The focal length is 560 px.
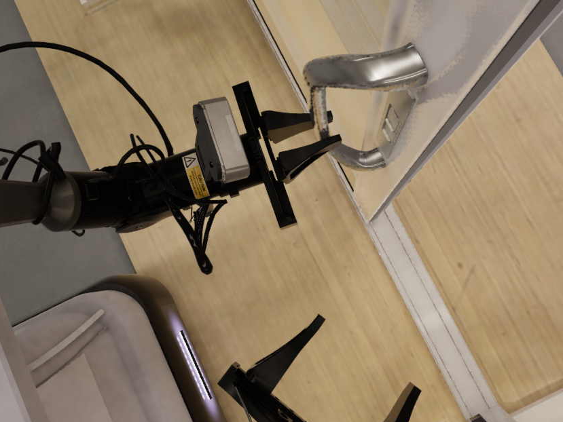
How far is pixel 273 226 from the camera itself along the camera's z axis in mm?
1476

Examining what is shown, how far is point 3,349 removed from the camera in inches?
28.93

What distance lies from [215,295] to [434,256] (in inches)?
22.51

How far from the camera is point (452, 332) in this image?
1.400 metres

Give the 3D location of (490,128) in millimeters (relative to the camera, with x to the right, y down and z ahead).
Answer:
(539, -213, 1438)

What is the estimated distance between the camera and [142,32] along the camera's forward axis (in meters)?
1.560

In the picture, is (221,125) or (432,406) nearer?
(221,125)

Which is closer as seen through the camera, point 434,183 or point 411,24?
point 411,24

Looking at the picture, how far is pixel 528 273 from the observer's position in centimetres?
139.9

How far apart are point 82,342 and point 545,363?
1073 mm

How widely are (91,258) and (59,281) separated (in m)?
0.108

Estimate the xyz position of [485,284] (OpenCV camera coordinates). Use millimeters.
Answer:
(513, 185, 1407)

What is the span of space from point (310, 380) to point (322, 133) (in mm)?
1009

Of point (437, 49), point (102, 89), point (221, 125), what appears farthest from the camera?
point (102, 89)

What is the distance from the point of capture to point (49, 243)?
155.8 centimetres

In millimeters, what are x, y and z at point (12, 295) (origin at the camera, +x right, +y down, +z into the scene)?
(-735, 231, 1556)

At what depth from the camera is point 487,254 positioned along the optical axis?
4.636 feet

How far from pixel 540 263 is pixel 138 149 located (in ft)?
3.851

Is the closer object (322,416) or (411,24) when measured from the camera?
(411,24)

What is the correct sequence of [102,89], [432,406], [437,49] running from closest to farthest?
1. [437,49]
2. [432,406]
3. [102,89]

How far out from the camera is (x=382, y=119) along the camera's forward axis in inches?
20.86

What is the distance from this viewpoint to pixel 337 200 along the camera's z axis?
4.804 ft

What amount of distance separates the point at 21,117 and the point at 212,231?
645mm
